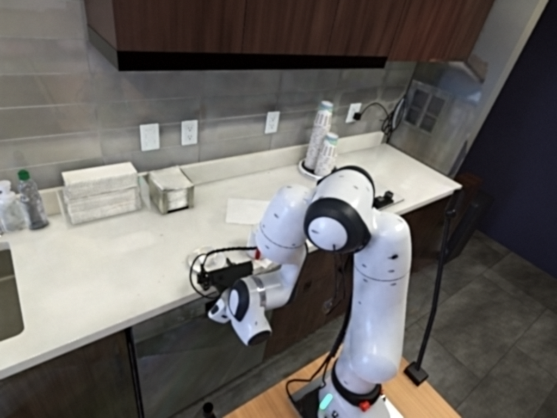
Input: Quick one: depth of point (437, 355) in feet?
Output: around 7.0 feet
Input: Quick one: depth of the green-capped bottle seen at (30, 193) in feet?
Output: around 3.8 feet
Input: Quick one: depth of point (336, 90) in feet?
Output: around 6.1 feet
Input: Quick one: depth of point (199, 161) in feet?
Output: around 5.2 feet
